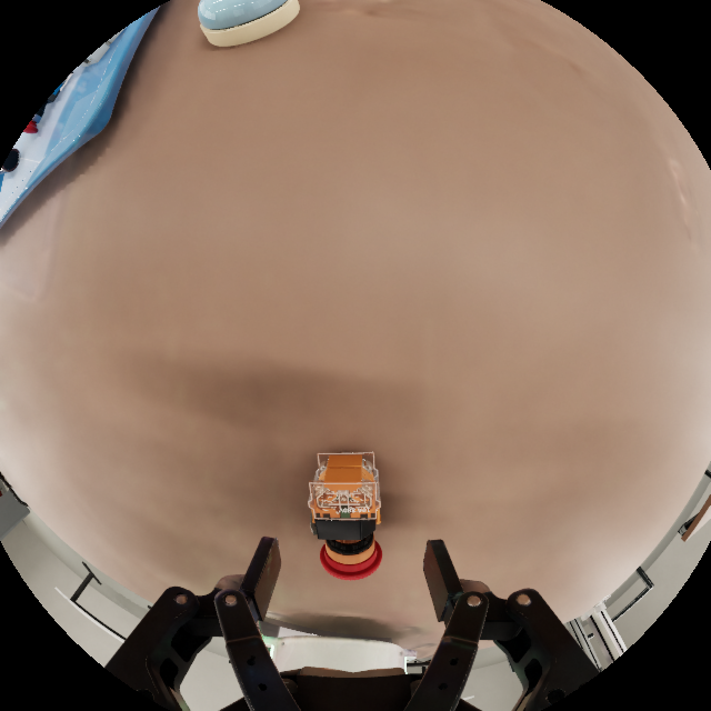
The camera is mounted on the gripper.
> So how far away from us is the spot at pixel (302, 578) in this picture, in centimetres? No need to be exact. Reply in plain English.
From the viewpoint of this photo, the spot at pixel (302, 578) is 18 centimetres away.
> Along the viewing direction, how far away is the spot at pixel (381, 610), in centimetres? No need to be exact. Reply in plain English.
The range from the camera to the spot at pixel (381, 610) is 20 centimetres.
> What's the distance from my viewpoint to the spot at pixel (351, 459), in centimetres? No need to be exact. Reply in plain English.
The range from the camera to the spot at pixel (351, 459) is 14 centimetres.
> Depth reading at the spot at pixel (131, 166), in centimetres? No need to be exact. Reply in plain English.
The z-distance from the camera to the spot at pixel (131, 166) is 10 centimetres.
> Depth reading at the spot at pixel (333, 409), in centimetres? No need to be exact. Reply in plain English.
The distance between the lens and the spot at pixel (333, 409) is 14 centimetres.
> From the spot at pixel (131, 166), how far is the spot at pixel (333, 409), in centimetres? No need to be exact. Reply in plain English.
The straight-line distance between the spot at pixel (131, 166) and the spot at pixel (333, 409) is 20 centimetres.
> Give the depth of the spot at pixel (294, 108) relative to the camera. Use centimetres. No need to be exact. Reply in plain English.
The spot at pixel (294, 108) appears at a camera distance of 10 centimetres.
> Could you tell me how far apart the spot at pixel (381, 610) and the spot at pixel (351, 459) really are, in centimetres? No need to be exact. Reply in plain English.
The actual distance between the spot at pixel (381, 610) and the spot at pixel (351, 459) is close to 22 centimetres.
